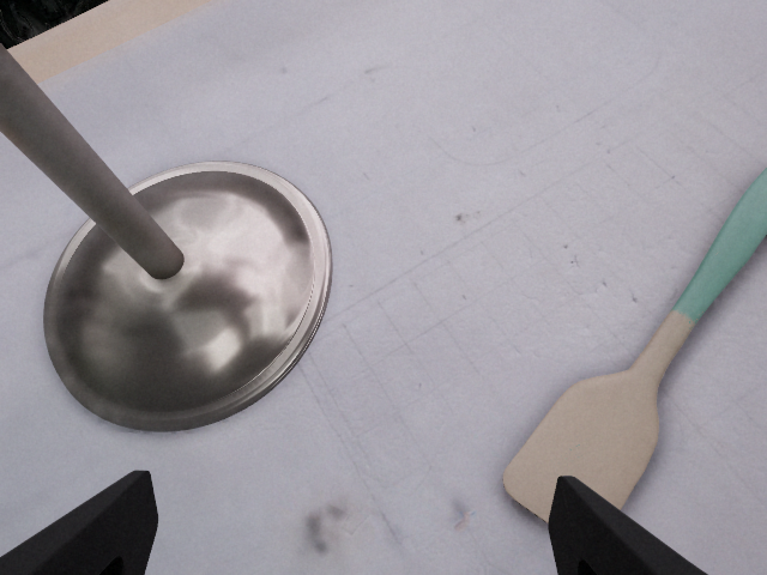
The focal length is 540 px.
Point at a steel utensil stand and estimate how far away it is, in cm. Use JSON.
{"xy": [153, 266], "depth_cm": 23.9}
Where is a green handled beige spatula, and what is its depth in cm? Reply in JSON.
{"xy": [611, 446], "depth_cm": 21.0}
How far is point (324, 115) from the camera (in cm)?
31.5
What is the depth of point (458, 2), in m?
0.346
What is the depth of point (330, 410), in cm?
23.4
